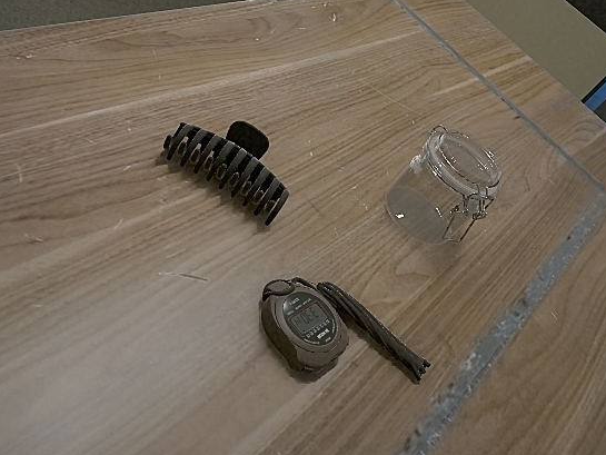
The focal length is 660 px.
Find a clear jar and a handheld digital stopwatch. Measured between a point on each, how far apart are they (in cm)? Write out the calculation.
Clear jar: pixel (455, 159), depth ≈ 58.3 cm
Handheld digital stopwatch: pixel (311, 320), depth ≈ 48.0 cm
Offset across the image ≈ 18.4 cm
Depth offset = 58.3 - 48.0 = 10.3 cm
Distance = √(offset across the image² + depth offset²) = √(18.4² + 10.3²) = 21.1 cm
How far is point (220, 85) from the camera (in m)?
0.656
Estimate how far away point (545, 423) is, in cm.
55.0
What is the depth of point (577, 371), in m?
0.616
